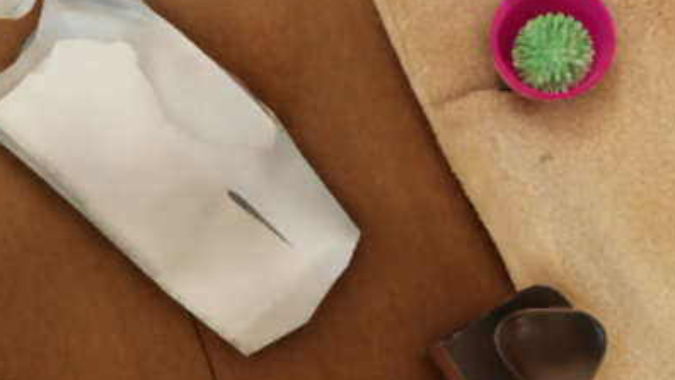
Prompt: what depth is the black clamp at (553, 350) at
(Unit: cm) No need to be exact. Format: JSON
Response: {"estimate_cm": 48}

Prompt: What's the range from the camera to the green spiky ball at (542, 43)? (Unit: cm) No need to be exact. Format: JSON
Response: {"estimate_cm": 58}

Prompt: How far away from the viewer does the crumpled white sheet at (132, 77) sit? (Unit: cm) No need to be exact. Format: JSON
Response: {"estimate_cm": 60}

